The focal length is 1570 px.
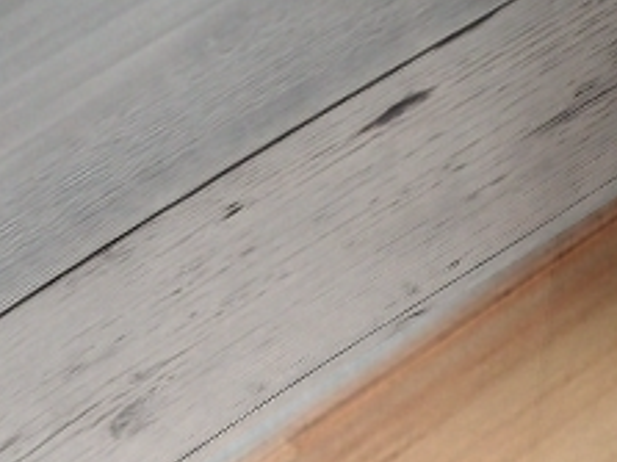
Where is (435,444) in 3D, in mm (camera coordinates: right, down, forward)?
(27, 46, 336)

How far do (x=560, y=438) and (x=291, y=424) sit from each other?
58 mm

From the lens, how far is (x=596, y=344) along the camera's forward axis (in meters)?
0.338

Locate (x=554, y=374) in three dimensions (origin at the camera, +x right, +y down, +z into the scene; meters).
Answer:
(0.053, 0.031, 0.337)

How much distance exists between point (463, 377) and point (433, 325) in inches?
0.54

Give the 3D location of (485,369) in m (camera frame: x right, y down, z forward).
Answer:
(0.038, 0.030, 0.340)

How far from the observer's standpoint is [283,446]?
34.1 cm

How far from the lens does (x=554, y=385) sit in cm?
33.7

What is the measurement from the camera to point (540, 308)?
34.3 centimetres

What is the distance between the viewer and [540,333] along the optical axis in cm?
34.1

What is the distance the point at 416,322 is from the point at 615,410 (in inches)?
1.88

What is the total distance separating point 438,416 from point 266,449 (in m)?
0.038

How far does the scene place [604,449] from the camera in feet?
1.083

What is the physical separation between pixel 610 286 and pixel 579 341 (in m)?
0.014

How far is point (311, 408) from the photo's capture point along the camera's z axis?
34.3 centimetres

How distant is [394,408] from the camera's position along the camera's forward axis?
0.340m

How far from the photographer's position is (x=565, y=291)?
1.127ft

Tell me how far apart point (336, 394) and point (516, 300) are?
1.75 inches
